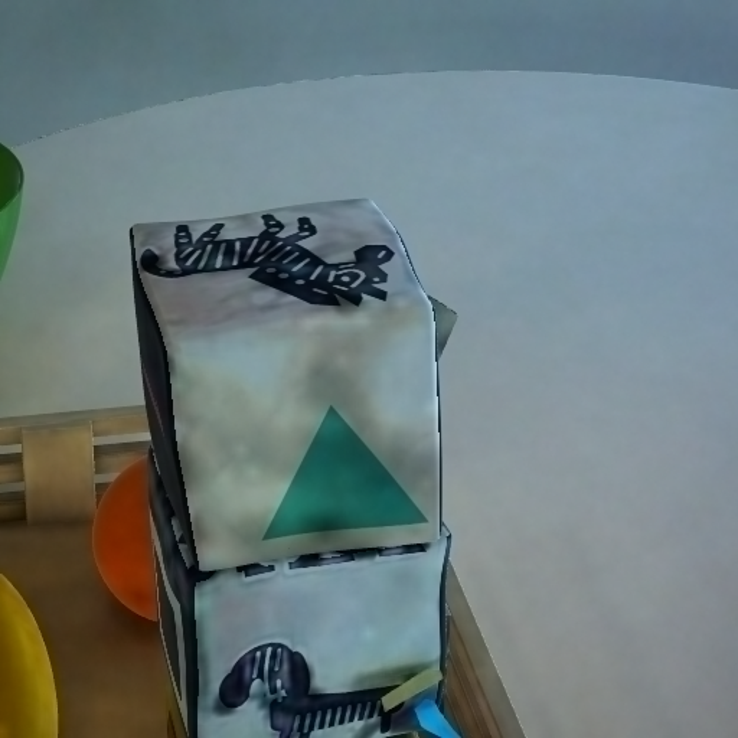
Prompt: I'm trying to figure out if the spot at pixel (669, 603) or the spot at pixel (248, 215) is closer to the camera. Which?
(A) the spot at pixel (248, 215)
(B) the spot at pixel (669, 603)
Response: (A)

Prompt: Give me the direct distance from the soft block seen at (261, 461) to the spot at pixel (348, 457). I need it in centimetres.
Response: 2.5 cm

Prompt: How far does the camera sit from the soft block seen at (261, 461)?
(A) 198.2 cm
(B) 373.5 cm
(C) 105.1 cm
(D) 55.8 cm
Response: (D)

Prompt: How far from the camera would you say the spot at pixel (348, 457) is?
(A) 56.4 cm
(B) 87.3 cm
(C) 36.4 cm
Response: (A)

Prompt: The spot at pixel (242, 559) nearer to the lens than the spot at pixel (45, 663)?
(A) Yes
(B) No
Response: (A)

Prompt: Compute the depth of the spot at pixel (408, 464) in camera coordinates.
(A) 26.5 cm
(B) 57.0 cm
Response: (B)

